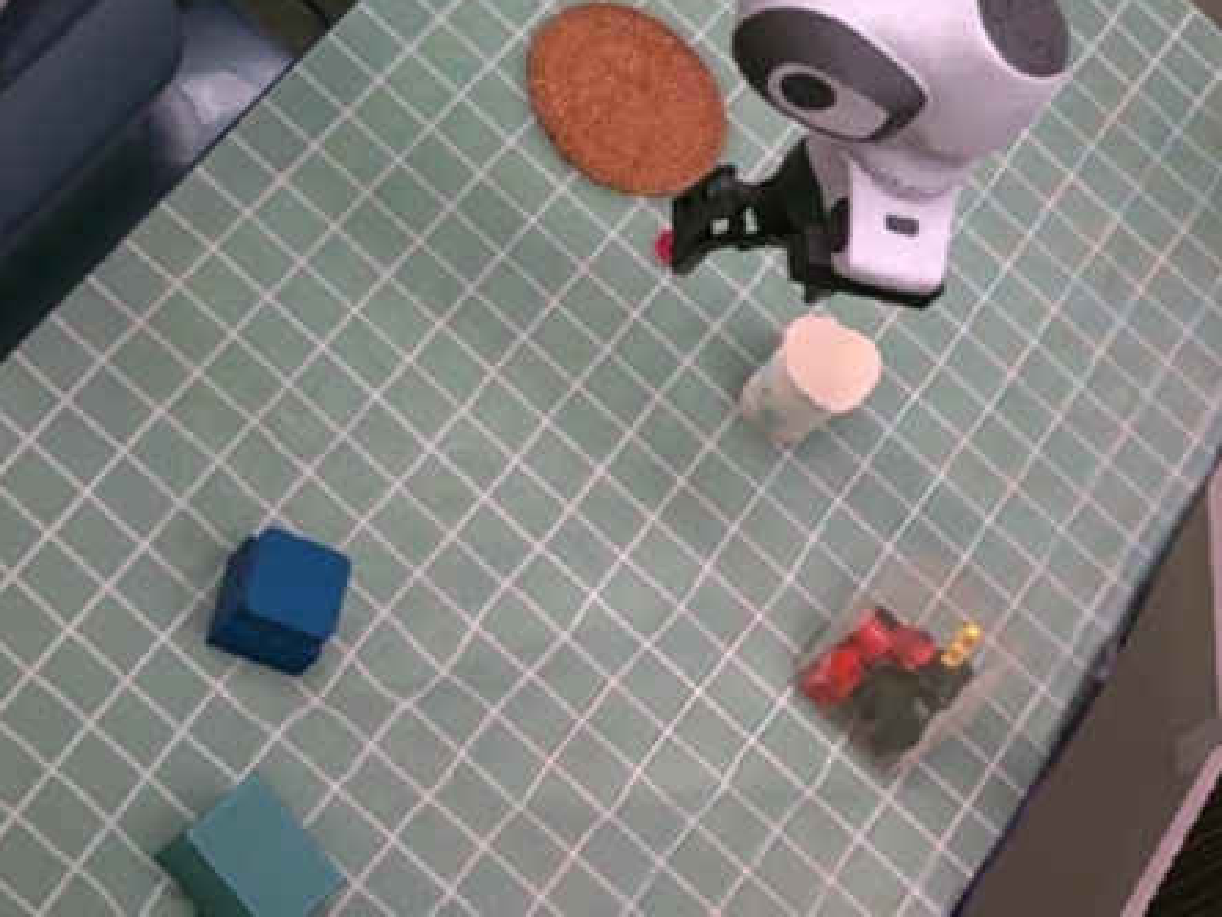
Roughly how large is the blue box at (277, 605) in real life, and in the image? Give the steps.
Real size ≈ 8.4 cm
Endpoints: (256, 663), (302, 537)
Size in the image = sqrt((302 - 256)^2 + (663 - 537)^2) = 134 px
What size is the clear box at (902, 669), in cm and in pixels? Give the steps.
Real size ≈ 13.4 cm
Endpoints: (839, 733), (978, 594)
Size in the image = sqrt((978 - 839)^2 + (733 - 594)^2) = 197 px
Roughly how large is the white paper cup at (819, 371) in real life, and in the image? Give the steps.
Real size ≈ 9.5 cm
Endpoints: (769, 440), (850, 330)
Size in the image = sqrt((850 - 769)^2 + (440 - 330)^2) = 137 px
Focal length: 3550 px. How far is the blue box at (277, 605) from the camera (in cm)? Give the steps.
Distance = focal length * real size / size in the image = 3550 * 8.4 / 134 = 222.5 cm
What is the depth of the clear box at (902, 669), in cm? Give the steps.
Distance = focal length * real size / size in the image = 3550 * 13.4 / 197 = 241.5 cm
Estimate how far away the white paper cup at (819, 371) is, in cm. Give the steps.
Distance = focal length * real size / size in the image = 3550 * 9.5 / 137 = 246.2 cm
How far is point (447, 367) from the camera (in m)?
2.34
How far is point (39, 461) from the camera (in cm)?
216.4
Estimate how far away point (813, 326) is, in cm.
242.4
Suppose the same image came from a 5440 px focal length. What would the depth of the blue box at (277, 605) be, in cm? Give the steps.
Distance = focal length * real size / size in the image = 5440 * 8.4 / 134 = 341.0 cm
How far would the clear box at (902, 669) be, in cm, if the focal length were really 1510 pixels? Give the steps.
Distance = focal length * real size / size in the image = 1510 * 13.4 / 197 = 102.7 cm
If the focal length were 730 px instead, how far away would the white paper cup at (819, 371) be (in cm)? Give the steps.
Distance = focal length * real size / size in the image = 730 * 9.5 / 137 = 50.6 cm
